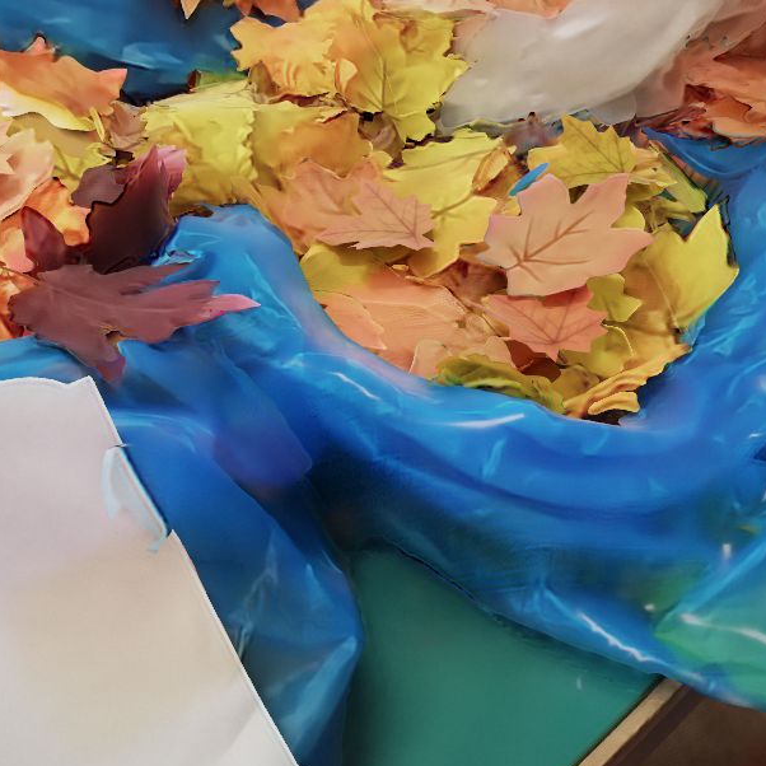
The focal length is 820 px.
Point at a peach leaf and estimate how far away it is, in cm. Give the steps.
Pixel: (546, 228)
Endpoints: (476, 257), (624, 201)
Span in pixels = sqrt((624 - 476)^2 + (257 - 201)^2) = 158 px
Physical span ≈ 8.1 cm
Distance = focal length * physical span / span in pixels = 820 * 8.1 / 158 = 42.0 cm
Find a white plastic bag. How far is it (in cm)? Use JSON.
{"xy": [512, 74], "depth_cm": 53.2}
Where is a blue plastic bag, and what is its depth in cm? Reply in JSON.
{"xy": [672, 584], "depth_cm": 32.6}
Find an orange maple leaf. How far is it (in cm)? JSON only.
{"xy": [546, 328], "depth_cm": 38.5}
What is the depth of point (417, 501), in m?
0.328
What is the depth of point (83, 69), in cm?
57.9
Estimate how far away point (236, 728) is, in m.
0.256
